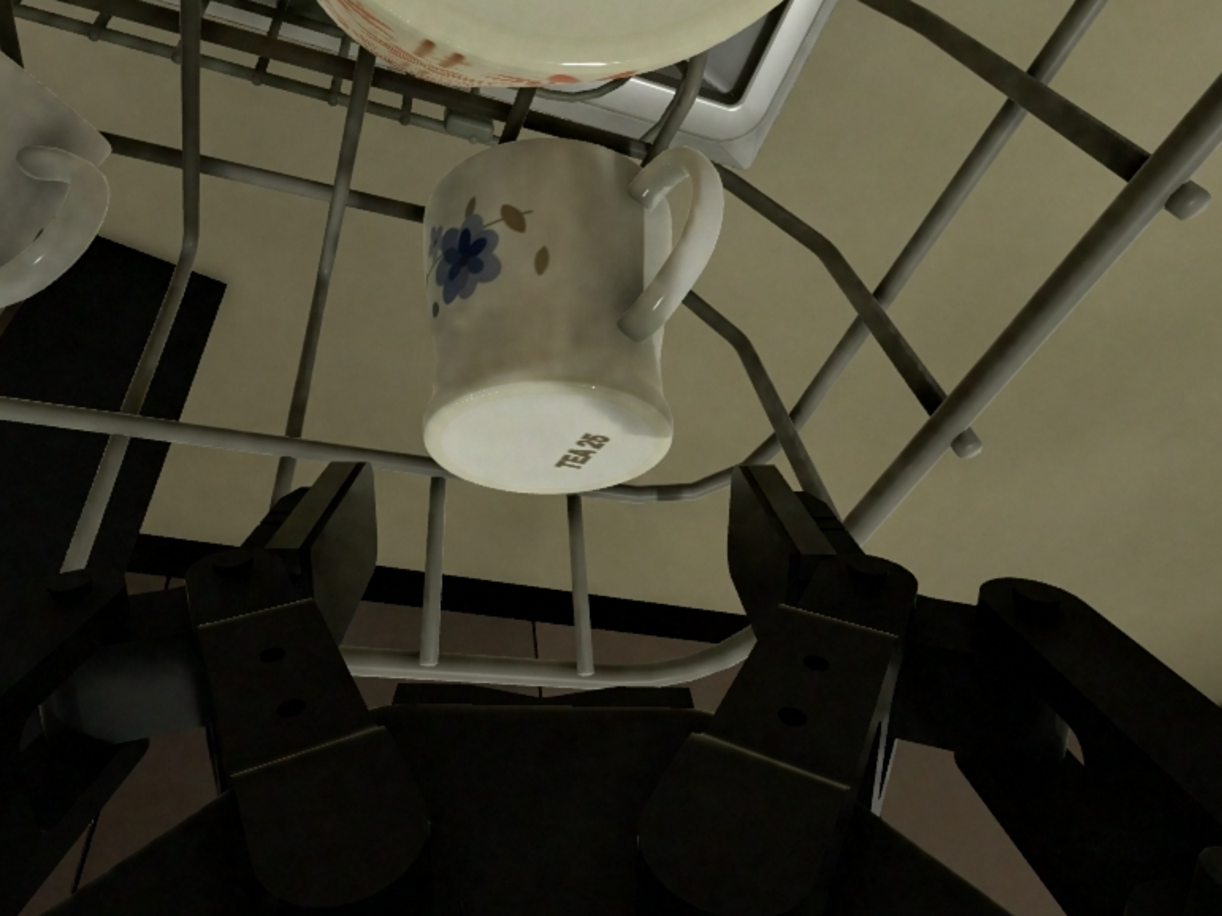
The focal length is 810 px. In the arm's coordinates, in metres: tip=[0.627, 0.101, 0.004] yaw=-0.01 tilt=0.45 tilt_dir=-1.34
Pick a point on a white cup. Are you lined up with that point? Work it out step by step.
White cup: at (582, 273)
Where the gripper would land: (538, 419)
Offset right in the image ≈ 0.012 m
Offset up in the image ≈ 0.023 m
Image right, in the arm's axes = (cos(yaw), sin(yaw)) = (cos(-0.01), sin(-0.01)) = (1.000, -0.010)
Image up, in the arm's axes = (-sin(yaw), cos(yaw)) = (0.010, 1.000)
Move = offset right · image right + offset up · image up = 0.012 · (1.000, -0.010) + 0.023 · (0.010, 1.000) = (0.012, 0.023) m
Target = tip + move = (0.627, 0.101) + (0.012, 0.023) = (0.639, 0.124) m
Length of the move = √(0.012² + 0.023²) = 0.026 m
Lined up (within 0.02 m)? 0.026 ≥ 0.02, so no
